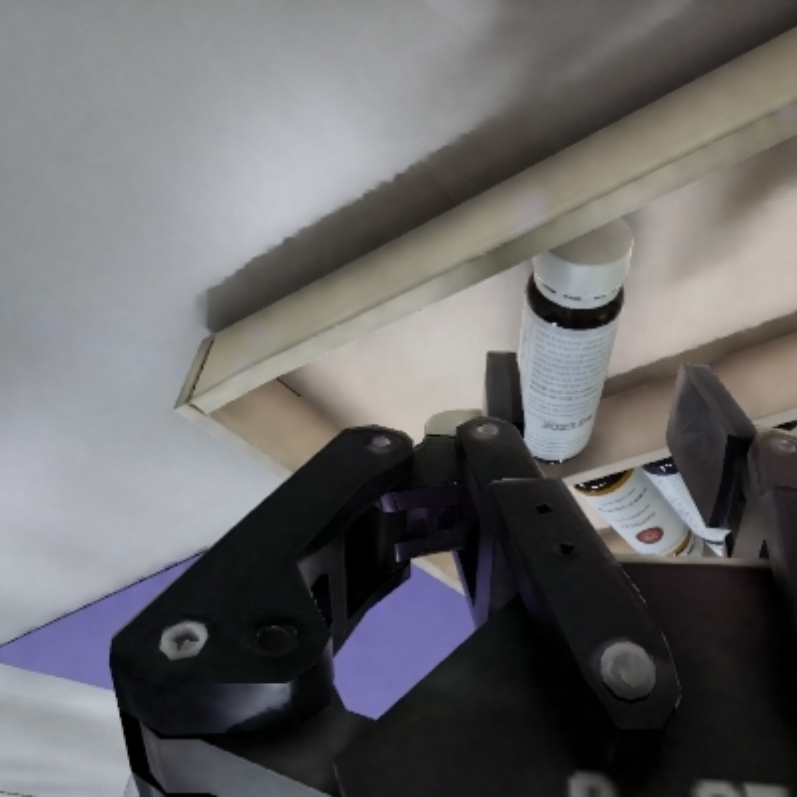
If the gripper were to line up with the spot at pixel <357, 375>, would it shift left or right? left
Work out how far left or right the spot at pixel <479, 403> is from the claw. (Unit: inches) 1 to the left
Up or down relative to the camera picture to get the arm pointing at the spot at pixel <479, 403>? down
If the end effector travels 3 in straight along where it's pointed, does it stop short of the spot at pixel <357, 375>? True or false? false
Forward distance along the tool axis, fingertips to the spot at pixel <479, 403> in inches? 2
